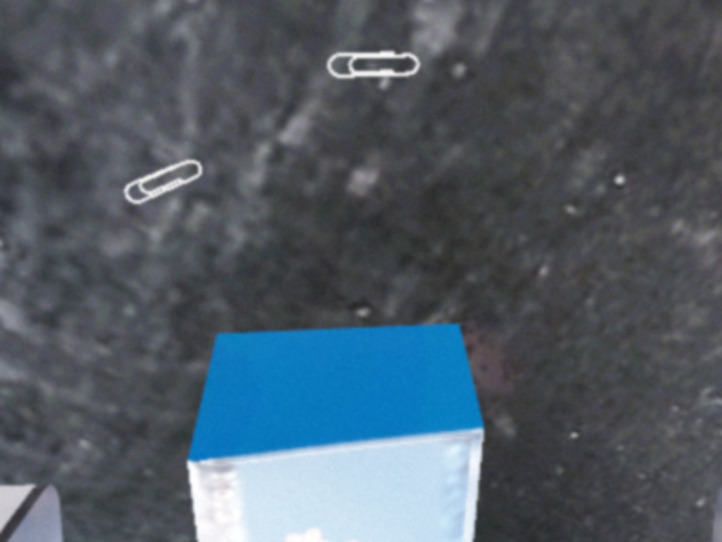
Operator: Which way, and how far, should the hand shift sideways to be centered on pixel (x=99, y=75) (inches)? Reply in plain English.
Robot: The lateral move that lines the hand up with pixel (x=99, y=75) is 3.2 in to the left.
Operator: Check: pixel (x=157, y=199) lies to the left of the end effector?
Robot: yes
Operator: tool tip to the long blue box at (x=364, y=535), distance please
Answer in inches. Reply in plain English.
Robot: From the end effector fingertips to the long blue box at (x=364, y=535) it is 1.5 in.
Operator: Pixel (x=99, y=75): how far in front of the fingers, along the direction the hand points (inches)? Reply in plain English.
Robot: Pixel (x=99, y=75) lies ahead of the gripper tips, along the gripper axis, by 6.3 in.
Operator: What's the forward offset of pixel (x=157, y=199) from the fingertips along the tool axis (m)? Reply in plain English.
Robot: The forward distance from the fingertips along the gripper's axis to pixel (x=157, y=199) is 0.172 m.
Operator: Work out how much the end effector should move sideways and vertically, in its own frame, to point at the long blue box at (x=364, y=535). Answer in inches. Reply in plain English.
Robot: To line the gripper up with the long blue box at (x=364, y=535) in its own frame, it should move 0.1 in to the left and 0.8 in down.
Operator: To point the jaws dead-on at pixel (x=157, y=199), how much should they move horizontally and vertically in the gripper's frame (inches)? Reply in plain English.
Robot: To line the gripper up with pixel (x=157, y=199) in its own frame, it should move 2.7 in to the left and 0.7 in up.
